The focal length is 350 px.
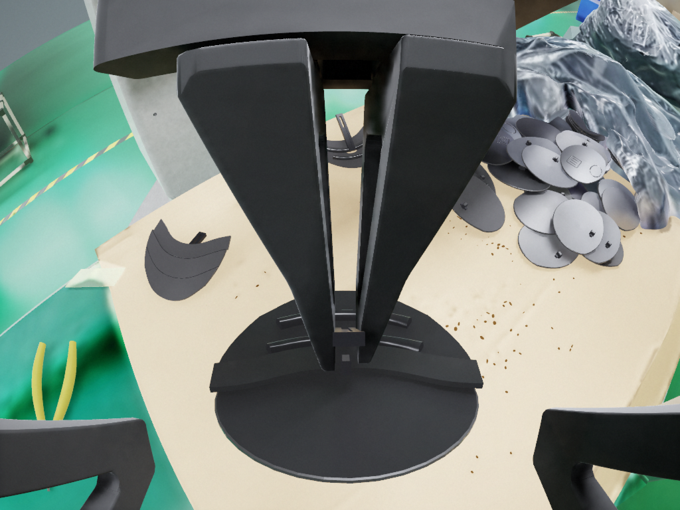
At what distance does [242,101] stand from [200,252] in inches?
9.40

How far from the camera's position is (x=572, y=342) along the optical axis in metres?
0.228

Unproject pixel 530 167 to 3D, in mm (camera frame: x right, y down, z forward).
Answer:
(201, -93, 328)

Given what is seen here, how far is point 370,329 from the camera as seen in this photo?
3.20 inches

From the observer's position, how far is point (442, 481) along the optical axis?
0.179m

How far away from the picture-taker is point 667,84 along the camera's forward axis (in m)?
0.495

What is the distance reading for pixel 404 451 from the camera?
0.069 m

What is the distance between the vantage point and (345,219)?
0.305m

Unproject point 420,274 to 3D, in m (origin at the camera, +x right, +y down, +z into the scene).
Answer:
(0.063, 0.015, 0.272)

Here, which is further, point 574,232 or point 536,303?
point 574,232

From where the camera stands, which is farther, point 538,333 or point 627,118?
point 627,118

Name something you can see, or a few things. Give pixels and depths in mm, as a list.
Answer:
- grey oval disc (589, 162): 317 mm
- yellow handled cutters (58, 415): 189 mm

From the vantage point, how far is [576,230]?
27.8cm

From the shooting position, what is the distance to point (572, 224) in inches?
11.12

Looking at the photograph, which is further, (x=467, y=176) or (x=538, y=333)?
(x=538, y=333)

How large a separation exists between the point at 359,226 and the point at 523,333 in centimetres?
20.2

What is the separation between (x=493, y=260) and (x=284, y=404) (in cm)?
24.3

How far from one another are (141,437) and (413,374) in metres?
0.073
